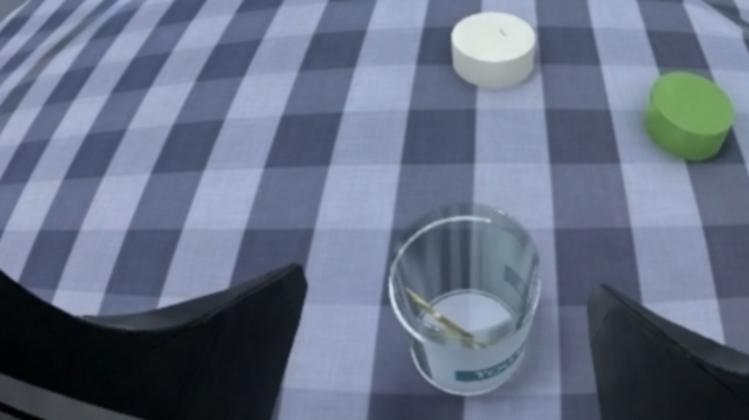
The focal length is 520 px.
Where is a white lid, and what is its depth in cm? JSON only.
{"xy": [478, 59], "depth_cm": 28.5}
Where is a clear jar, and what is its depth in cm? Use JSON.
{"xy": [471, 247], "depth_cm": 19.2}
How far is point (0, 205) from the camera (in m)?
0.28
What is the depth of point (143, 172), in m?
0.28
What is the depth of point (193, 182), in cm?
27.3
